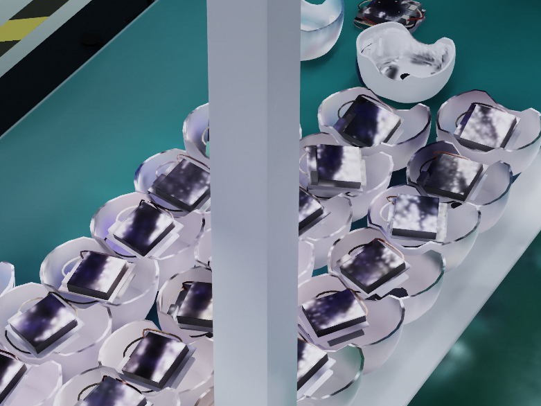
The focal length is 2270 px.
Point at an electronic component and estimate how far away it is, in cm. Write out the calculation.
Position in the image: (426, 231)
Opposite edges: (375, 197), (473, 244)
Size in pixels = √((473 - 375)² + (244 - 197)²) = 109 px
Actual size ≈ 9.1 cm
Distance from the camera = focal length · actual size / size in pixels = 2270 · 9.1 / 109 = 189.5 cm
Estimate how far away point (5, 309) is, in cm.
172.6
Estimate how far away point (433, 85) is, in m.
1.988
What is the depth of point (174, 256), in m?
1.758
